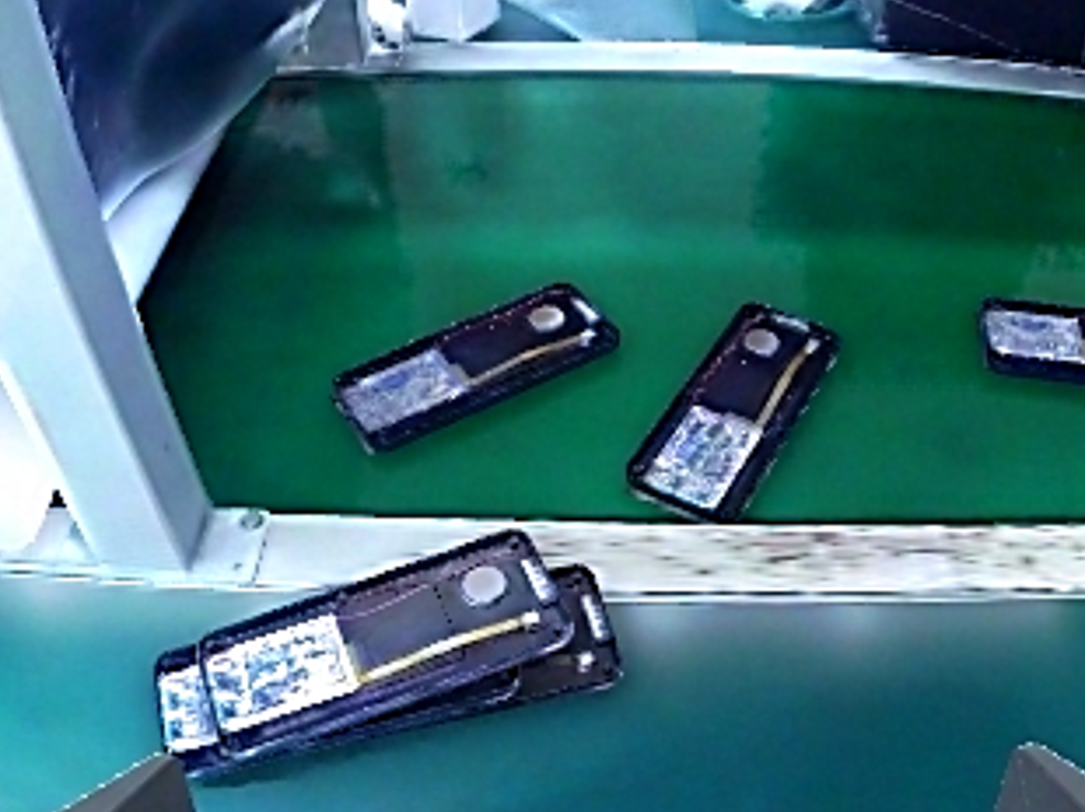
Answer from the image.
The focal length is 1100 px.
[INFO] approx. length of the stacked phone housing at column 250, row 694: 13.5 cm
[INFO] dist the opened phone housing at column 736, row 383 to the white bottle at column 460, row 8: 39.7 cm
